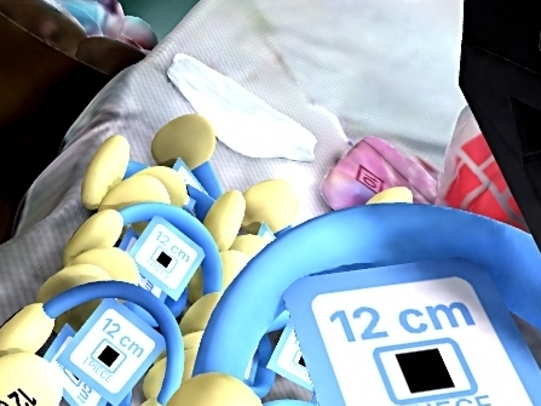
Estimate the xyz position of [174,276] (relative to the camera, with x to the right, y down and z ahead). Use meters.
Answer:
(-0.060, 0.046, 0.632)

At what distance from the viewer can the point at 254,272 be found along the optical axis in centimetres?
19.4

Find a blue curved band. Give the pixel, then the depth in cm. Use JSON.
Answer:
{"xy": [414, 321], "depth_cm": 19.6}

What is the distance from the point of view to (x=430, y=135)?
1.169 m

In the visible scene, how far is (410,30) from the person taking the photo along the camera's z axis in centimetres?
137.8

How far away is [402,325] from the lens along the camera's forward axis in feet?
0.641

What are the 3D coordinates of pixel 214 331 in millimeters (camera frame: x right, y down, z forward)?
(-10, 23, 183)

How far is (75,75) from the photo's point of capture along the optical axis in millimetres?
1097

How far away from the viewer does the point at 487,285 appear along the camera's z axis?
0.671 ft

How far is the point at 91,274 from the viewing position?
1.830 ft

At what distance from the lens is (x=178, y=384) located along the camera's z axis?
53.3cm
